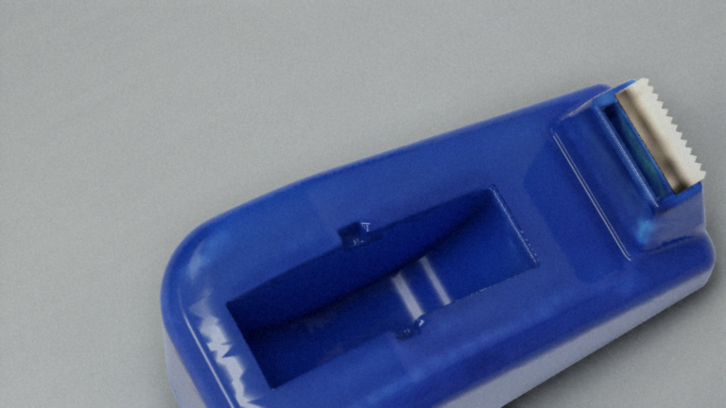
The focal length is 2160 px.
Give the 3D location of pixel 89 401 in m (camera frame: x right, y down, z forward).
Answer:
(-0.060, 0.044, 0.475)

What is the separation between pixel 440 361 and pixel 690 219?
0.211 ft

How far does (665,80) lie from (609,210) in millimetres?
56

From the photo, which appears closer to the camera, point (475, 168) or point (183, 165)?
point (475, 168)

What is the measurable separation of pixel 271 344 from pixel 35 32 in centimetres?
9.7

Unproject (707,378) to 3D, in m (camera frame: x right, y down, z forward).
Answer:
(0.077, 0.039, 0.480)

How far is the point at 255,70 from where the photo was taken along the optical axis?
19.67 inches

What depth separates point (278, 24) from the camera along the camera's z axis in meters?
0.50

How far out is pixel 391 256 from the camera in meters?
0.47

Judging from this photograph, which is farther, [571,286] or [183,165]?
[183,165]

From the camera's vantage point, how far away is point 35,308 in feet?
1.58

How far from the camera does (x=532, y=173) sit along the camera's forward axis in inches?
18.03

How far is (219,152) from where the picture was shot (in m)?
0.49

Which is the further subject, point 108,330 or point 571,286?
point 108,330

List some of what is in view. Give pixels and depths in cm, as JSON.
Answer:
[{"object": "blue tape dispenser", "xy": [618, 241], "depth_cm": 45.7}]

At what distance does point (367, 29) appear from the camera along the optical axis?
503 mm

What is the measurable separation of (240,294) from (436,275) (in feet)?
0.20

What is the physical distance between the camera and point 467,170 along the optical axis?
0.45 meters
